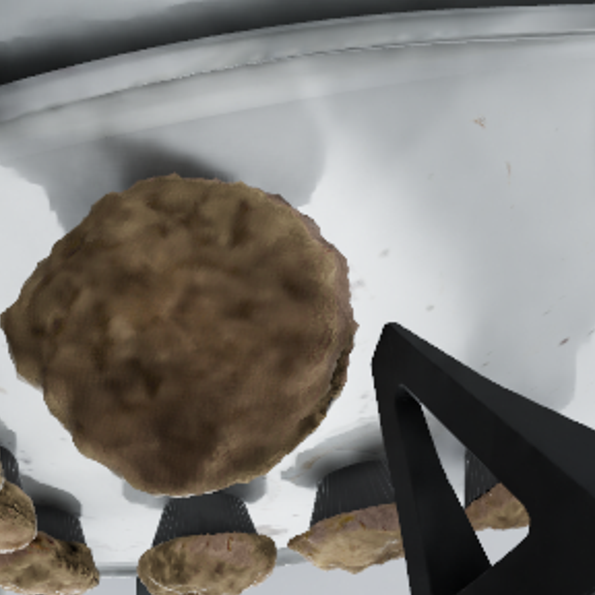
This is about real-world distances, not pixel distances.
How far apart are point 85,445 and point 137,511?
0.750 feet

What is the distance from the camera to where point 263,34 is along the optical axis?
9.9cm

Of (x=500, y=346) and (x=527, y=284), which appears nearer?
(x=527, y=284)

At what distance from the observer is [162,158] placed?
120 mm

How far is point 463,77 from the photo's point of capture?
0.397ft

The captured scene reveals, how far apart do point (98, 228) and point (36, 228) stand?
40 mm

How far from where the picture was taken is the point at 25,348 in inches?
3.79

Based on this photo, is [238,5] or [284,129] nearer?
[238,5]

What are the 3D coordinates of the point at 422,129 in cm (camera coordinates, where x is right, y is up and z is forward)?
(3.5, 4.4, 13.0)

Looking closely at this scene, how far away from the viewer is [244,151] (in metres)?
0.124

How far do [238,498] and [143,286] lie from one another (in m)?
0.223

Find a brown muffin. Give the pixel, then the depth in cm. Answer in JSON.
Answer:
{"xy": [195, 383], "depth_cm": 9.7}

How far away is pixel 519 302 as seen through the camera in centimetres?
19.9

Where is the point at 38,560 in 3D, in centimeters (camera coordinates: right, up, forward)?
(-13.3, -15.5, 23.5)

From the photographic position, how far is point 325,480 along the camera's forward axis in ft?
0.922

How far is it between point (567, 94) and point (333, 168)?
77mm

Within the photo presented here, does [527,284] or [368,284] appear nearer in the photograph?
[368,284]

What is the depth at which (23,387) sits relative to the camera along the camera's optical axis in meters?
0.180
